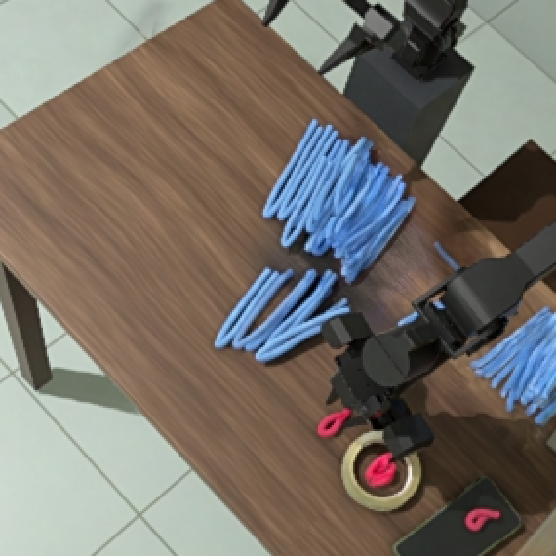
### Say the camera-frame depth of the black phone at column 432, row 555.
1.07 meters

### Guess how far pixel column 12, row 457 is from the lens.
1.79 meters

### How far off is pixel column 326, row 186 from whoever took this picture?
1.27 meters

